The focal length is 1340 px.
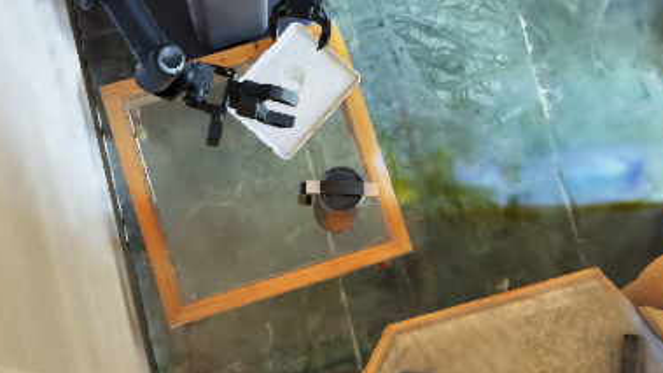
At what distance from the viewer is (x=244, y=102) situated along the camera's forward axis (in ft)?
9.358

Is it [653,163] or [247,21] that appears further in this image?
[653,163]

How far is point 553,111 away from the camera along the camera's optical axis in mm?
3680

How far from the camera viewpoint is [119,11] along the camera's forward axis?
2.830 meters

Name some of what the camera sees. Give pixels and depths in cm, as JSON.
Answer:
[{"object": "steel pitcher", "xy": [340, 225], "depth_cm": 309.4}]

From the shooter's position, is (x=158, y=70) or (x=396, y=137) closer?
(x=158, y=70)

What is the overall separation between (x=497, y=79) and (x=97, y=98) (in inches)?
42.98

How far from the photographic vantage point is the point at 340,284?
3565mm

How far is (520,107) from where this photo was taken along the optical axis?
3.677 metres

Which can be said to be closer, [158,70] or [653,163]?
[158,70]

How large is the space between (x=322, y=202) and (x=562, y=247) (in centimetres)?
94.2

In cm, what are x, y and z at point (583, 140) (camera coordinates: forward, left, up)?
(366.8, -68.7, 12.4)

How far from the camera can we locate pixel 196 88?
2869 mm

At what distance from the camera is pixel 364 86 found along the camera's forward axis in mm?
3669

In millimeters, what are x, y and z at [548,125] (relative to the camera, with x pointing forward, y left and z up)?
(3672, -592, 167)

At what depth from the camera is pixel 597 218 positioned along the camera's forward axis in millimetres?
3629

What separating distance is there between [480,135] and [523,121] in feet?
0.417

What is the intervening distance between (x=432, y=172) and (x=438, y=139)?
0.093 meters
